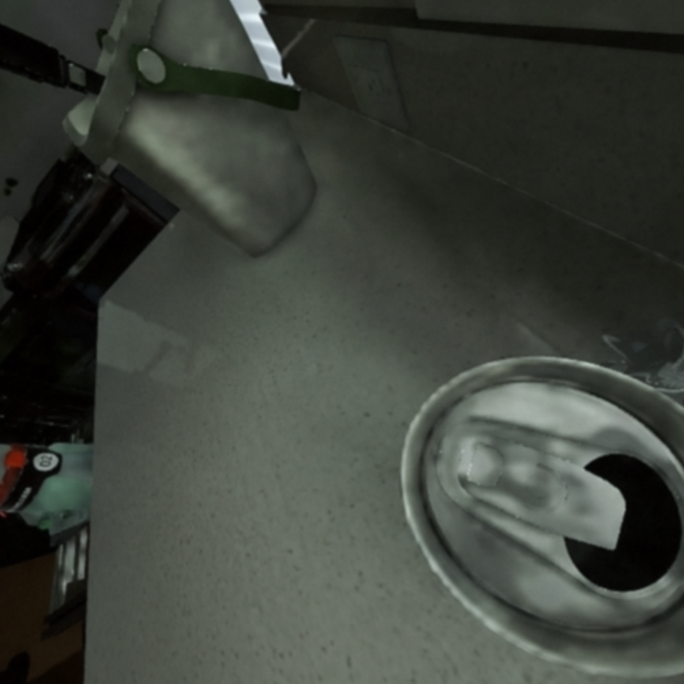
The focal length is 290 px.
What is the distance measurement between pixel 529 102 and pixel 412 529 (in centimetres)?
27.0

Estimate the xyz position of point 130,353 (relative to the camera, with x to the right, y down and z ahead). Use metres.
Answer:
(-0.378, 0.025, 0.483)

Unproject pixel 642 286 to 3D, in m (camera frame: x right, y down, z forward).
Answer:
(0.188, -0.032, 0.199)

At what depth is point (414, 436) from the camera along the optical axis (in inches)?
2.77

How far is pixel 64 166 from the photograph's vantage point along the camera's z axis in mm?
1612

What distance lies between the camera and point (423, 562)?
0.180m

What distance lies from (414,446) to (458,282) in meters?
0.217

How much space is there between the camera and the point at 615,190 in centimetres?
20.2

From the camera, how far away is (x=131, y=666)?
9.23 inches

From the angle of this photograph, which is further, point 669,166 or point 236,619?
point 236,619

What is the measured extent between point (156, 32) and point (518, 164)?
0.978ft

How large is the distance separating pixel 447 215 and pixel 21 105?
7.893ft

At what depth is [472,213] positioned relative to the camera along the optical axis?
283mm

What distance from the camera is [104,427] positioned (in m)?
0.427

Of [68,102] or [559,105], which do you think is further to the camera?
[68,102]

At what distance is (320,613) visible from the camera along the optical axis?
0.191 meters

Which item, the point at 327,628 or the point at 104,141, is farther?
the point at 104,141

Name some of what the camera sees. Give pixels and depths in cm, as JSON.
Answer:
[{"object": "bin", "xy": [196, 63], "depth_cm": 25.8}, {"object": "metal drink can", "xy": [641, 572], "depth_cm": 6.5}]
